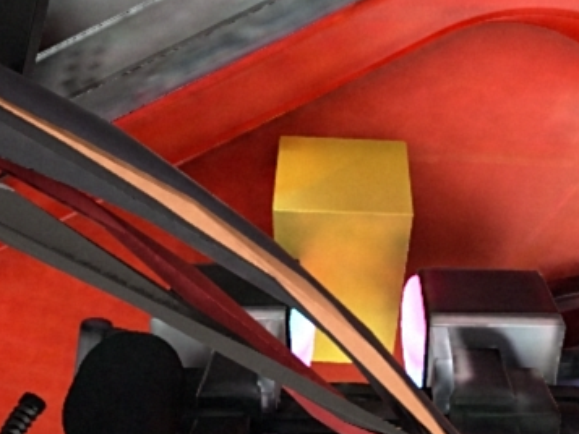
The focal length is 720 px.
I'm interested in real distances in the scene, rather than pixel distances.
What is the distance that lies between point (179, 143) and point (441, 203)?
0.220 ft

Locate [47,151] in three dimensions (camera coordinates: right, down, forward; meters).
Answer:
(-0.013, -0.004, 0.041)

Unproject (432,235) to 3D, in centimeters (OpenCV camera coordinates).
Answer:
(3.7, 0.5, 18.5)

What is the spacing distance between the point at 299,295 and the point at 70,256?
0.017 m

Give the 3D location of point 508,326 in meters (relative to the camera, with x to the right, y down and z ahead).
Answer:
(0.042, 0.021, 0.135)

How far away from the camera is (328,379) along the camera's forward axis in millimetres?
206

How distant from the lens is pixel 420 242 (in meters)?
0.186

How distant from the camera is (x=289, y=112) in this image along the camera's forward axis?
173 mm

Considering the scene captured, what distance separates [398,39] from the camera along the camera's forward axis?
14.9 cm

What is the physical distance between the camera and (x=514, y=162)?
17.5 cm

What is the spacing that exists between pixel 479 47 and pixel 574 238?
58mm

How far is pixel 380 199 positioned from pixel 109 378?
0.075 metres

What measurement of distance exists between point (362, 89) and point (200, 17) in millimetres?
41

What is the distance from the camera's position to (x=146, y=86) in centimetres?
17.3

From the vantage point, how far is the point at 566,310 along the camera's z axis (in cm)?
17.9

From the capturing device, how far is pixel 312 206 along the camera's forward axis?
0.516ft

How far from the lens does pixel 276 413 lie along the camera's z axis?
13.0 centimetres
